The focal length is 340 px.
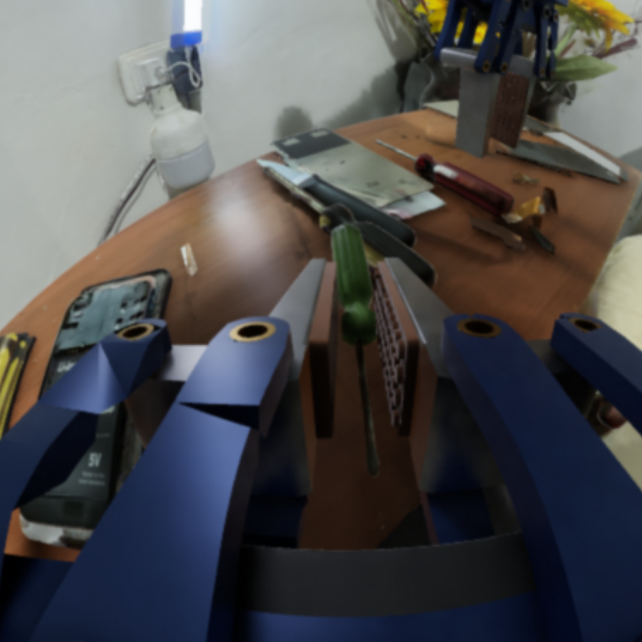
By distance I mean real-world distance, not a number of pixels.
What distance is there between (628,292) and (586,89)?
2.225 ft

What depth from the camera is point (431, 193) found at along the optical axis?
0.223 metres

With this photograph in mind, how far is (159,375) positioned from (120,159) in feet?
1.478

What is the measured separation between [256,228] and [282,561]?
210 millimetres

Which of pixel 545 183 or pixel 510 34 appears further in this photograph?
pixel 545 183

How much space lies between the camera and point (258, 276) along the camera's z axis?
7.19 inches

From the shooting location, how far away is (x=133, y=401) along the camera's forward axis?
4.4cm

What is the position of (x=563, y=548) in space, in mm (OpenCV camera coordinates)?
(14, 13, 13)

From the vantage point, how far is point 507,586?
1.5 centimetres

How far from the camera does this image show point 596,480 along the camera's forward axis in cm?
1.7

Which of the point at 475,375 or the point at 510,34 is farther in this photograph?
the point at 510,34

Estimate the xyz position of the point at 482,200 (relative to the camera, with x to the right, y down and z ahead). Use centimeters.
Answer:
(10.8, -8.2, 20.3)

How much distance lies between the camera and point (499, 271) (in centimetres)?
17.4

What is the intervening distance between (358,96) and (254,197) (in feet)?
1.795

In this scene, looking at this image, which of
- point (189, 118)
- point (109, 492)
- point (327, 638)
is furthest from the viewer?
point (189, 118)

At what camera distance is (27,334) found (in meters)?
0.168

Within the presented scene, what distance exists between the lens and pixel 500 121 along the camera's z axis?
186mm
